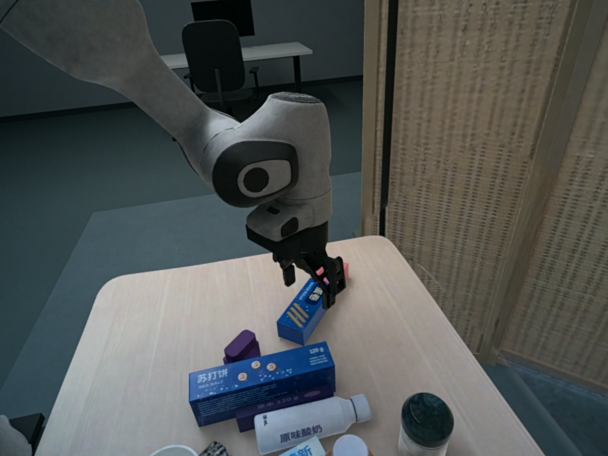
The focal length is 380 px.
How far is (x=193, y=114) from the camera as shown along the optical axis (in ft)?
1.691

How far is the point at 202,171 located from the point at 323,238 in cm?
20.5

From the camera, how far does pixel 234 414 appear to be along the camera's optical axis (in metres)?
0.575

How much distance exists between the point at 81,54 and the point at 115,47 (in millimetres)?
30

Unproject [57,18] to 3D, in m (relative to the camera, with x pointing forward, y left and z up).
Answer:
(0.309, 0.199, 0.169)

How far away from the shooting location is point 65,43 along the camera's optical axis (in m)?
0.322

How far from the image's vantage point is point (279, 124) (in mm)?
467

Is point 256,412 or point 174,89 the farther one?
point 256,412

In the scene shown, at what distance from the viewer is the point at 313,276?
0.606m

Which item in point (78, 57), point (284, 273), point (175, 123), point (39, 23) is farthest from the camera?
point (284, 273)

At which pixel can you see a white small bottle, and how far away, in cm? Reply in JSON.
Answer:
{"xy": [336, 419], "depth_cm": 52.7}

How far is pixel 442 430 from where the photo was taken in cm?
45.1

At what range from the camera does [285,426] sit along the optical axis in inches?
20.37

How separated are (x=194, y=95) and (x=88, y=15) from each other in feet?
0.648

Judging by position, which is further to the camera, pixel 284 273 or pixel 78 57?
pixel 284 273

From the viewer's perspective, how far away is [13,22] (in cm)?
30.9

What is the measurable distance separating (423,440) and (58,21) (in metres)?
0.560

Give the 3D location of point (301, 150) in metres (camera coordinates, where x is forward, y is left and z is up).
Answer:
(0.487, 0.003, 0.099)
